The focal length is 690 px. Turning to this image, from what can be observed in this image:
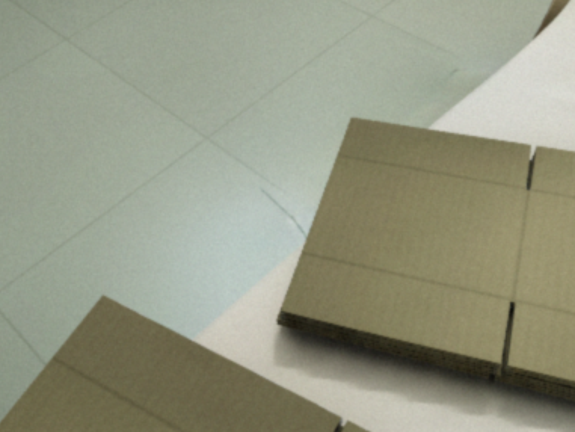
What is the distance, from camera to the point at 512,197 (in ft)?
1.540

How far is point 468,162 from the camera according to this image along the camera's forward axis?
49.1 cm

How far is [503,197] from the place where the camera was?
47.0cm

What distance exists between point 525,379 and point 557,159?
166mm

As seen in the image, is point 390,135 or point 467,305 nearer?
point 467,305

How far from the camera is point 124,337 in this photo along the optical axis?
411 millimetres

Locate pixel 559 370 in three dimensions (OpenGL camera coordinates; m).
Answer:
(0.150, -0.086, -0.391)

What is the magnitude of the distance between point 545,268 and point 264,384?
0.615 feet

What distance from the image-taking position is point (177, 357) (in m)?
0.401

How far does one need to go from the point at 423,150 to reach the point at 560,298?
0.141 meters

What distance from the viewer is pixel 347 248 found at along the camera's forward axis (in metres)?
0.451

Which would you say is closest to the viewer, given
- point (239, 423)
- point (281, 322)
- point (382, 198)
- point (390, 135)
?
point (239, 423)

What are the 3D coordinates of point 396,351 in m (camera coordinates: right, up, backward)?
(0.066, -0.082, -0.422)

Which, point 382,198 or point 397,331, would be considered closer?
point 397,331

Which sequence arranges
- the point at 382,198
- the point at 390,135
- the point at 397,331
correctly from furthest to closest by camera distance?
the point at 390,135, the point at 382,198, the point at 397,331

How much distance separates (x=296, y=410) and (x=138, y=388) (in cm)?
9.1

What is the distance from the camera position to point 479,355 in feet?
1.310

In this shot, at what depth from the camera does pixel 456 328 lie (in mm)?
411

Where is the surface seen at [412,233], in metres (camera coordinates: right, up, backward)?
(0.081, -0.011, -0.456)

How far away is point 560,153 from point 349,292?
18.7 centimetres

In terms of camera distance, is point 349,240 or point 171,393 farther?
point 349,240

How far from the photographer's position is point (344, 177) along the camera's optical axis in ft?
1.606

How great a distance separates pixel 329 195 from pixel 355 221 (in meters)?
0.028
